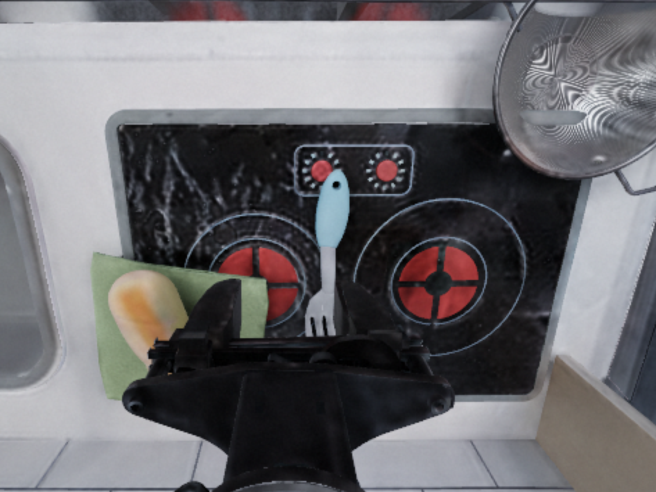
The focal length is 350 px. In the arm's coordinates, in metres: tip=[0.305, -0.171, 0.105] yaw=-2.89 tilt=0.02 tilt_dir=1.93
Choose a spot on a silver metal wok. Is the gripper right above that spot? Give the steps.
Silver metal wok: pixel (540, 71)
Spot straight below the gripper: (288, 263)
Error right in the picture ≈ 0.137 m
Error up in the picture ≈ 0.110 m
Picture right, in the arm's axes = (cos(yaw), sin(yaw)) = (cos(-2.89), sin(-2.89)) = (-0.969, -0.249)
Picture up, in the arm's axes = (-sin(yaw), cos(yaw)) = (0.249, -0.969)
Move = error right · picture right + error up · picture up = 0.137 · (-0.969, -0.249) + 0.110 · (0.249, -0.969) = (-0.105, -0.141) m
Target = tip + move = (0.305, -0.171) + (-0.105, -0.141) = (0.200, -0.312) m
Length of the move = √((-0.105)² + (-0.141)²) = 0.176 m
Lined up (within 0.02 m)? 0.176 ≥ 0.02, so no
